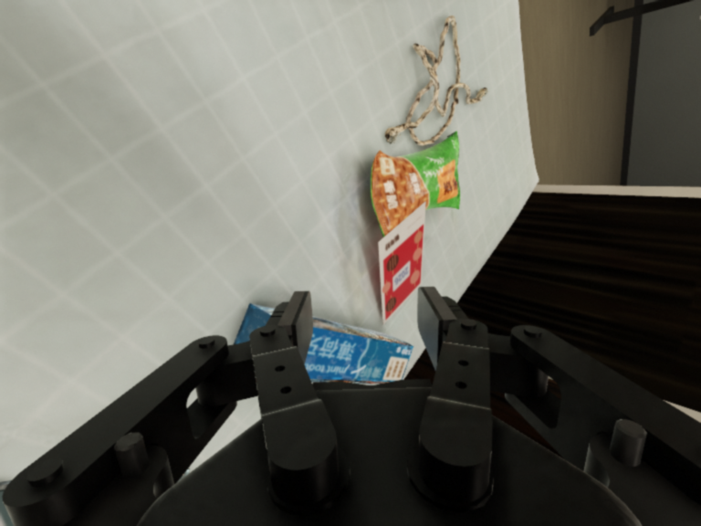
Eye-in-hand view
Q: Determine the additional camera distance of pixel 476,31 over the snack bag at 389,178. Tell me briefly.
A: 11.9 centimetres farther.
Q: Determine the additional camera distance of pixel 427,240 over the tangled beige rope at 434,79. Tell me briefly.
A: 10.2 centimetres farther.
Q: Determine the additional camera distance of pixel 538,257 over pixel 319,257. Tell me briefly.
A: 56.1 centimetres farther.
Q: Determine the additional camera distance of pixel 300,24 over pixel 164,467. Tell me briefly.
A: 22.0 centimetres farther.
